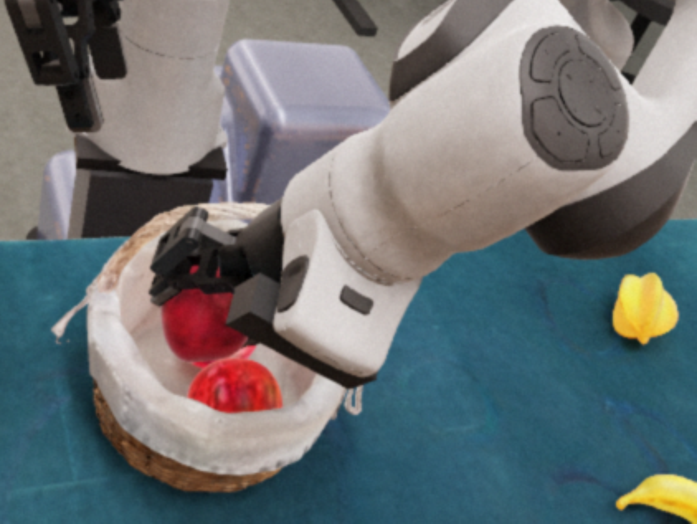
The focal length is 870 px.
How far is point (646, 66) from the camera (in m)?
0.55
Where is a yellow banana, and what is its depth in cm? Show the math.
Pixel: (666, 490)
Edges: (657, 508), (664, 474)
Span in the image = sqrt((664 - 657)**2 + (508 - 474)**2) = 35 px
True span ~ 3.1 cm
Distance = focal length * true span / span in the image = 870 * 3.1 / 35 = 77.1 cm
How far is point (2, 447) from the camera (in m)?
0.68
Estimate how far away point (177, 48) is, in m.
0.89
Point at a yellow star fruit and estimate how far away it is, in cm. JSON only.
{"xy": [631, 313], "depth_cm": 95.3}
